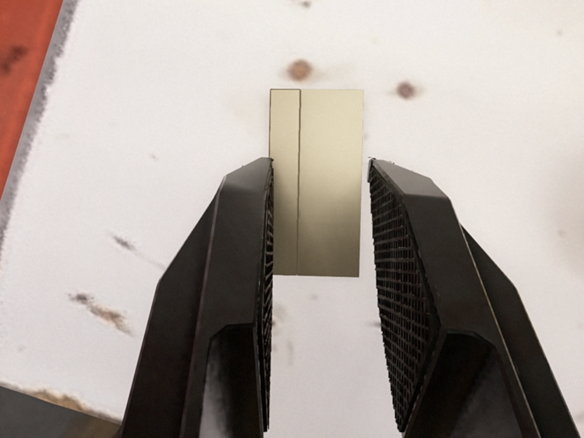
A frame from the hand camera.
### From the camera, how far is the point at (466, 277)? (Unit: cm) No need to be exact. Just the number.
6

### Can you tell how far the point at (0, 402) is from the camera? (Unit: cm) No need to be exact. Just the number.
19

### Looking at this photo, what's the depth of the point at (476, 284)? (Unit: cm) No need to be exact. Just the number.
6

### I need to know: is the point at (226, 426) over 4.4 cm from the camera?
yes

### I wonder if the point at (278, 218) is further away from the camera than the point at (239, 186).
yes

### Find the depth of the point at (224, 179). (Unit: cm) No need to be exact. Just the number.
8

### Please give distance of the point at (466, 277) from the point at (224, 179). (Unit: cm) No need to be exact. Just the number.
4

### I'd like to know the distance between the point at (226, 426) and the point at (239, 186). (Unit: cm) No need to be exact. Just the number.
4

